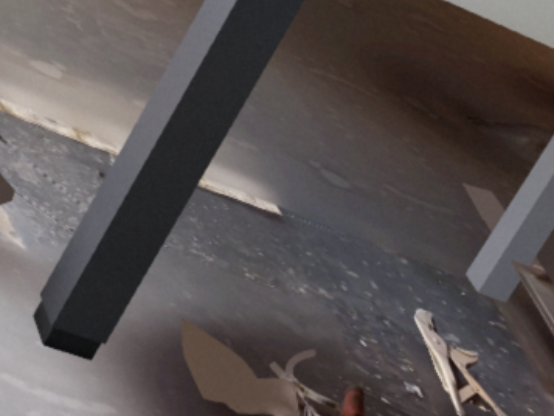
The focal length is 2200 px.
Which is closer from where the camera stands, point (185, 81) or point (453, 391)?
point (185, 81)

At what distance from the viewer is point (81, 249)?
180.1cm

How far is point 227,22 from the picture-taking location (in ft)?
5.60

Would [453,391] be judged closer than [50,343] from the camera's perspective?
No

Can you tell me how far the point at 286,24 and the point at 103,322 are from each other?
0.971 feet

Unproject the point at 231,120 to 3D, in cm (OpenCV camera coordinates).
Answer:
(-3.6, -7.0, 175.2)

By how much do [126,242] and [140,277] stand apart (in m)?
0.04

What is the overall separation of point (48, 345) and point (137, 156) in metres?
0.18

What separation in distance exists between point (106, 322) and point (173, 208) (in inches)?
4.54

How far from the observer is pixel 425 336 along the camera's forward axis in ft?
7.17

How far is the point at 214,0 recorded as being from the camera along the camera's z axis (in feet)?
5.68

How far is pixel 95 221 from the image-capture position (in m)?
1.79

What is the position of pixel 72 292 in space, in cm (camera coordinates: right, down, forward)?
(-16.6, 6.9, 179.1)

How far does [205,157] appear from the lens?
1.76 metres

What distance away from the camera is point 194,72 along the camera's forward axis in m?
1.72

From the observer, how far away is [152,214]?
1.78 m

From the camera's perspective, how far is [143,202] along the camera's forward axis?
5.798ft

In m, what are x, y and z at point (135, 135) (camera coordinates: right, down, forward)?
(-0.114, -0.058, 1.780)

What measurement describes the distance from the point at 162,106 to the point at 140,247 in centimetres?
11.9

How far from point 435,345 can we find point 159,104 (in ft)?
1.76
